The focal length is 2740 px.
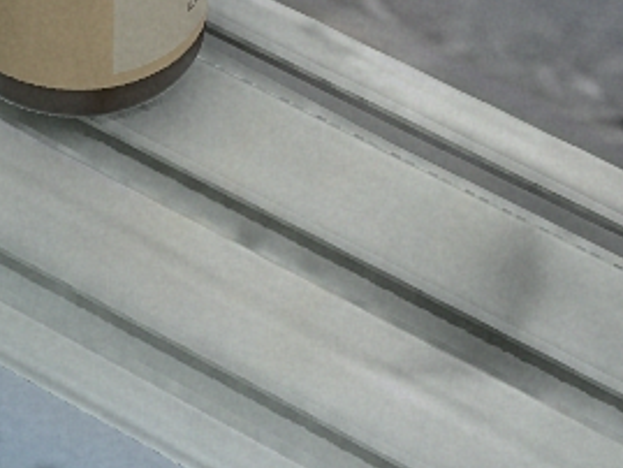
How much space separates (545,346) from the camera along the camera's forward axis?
41.5 centimetres

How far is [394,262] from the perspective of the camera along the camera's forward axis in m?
0.424

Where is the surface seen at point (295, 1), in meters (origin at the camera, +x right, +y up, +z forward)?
(-0.003, 0.040, 0.467)

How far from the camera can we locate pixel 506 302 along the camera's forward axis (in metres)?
0.420

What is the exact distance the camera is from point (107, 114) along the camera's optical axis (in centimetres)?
43.8

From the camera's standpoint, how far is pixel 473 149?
17.39 inches

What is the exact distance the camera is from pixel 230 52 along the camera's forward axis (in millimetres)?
461

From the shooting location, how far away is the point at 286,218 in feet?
1.409

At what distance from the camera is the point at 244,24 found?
1.498 ft

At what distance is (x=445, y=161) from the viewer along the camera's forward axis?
447 millimetres

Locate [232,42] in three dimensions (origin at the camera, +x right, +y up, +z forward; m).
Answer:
(-0.013, 0.032, 0.460)

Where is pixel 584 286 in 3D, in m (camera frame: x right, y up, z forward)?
(0.042, -0.008, 0.423)
